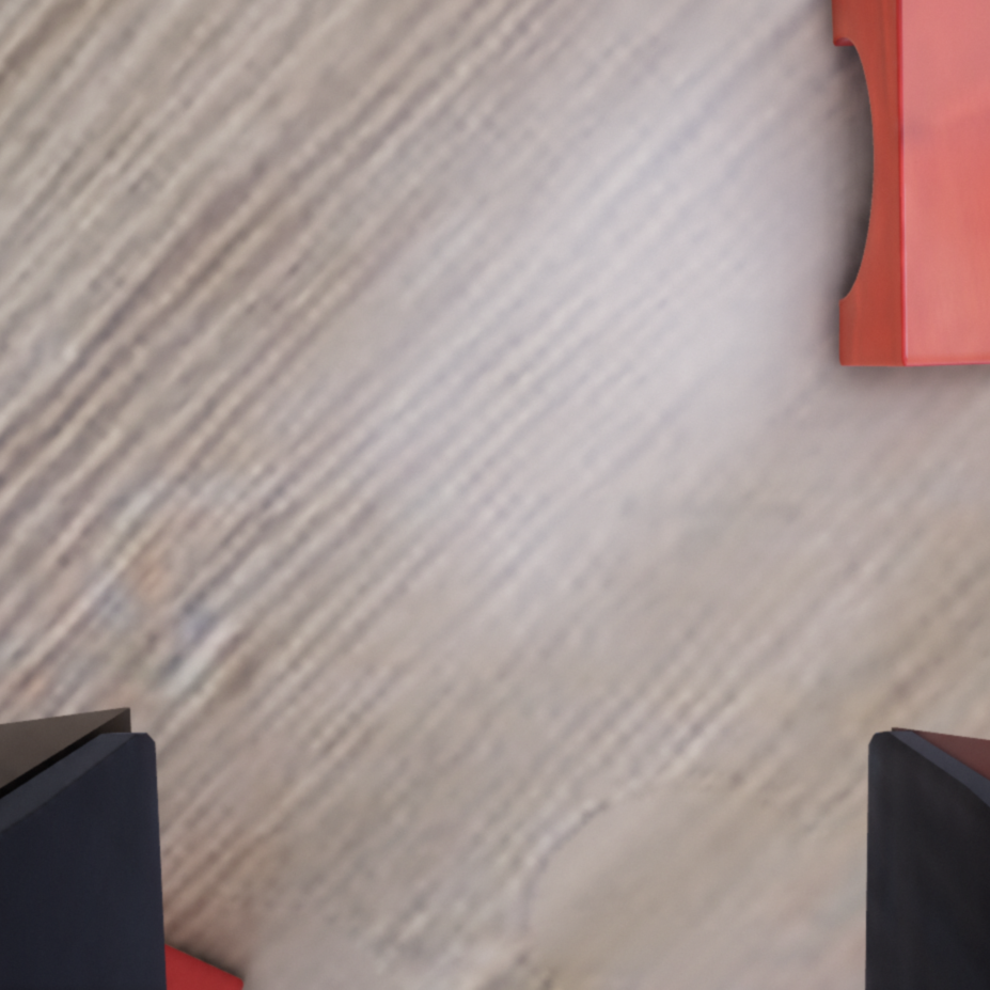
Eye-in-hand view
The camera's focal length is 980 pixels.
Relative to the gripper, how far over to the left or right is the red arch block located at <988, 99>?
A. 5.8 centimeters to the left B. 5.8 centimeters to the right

B.

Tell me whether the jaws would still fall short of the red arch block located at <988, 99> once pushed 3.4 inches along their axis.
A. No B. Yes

A.

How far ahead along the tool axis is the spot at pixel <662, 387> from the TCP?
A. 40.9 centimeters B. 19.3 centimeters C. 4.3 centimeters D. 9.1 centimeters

D.

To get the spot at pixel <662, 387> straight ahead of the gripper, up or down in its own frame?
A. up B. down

A.

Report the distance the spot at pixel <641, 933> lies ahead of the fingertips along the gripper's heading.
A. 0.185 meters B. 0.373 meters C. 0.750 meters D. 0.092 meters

D.

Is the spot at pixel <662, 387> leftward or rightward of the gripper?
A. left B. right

B.

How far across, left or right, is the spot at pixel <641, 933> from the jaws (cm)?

1.8 centimeters to the right

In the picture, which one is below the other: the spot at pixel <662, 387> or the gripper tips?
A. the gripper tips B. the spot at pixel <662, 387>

A.

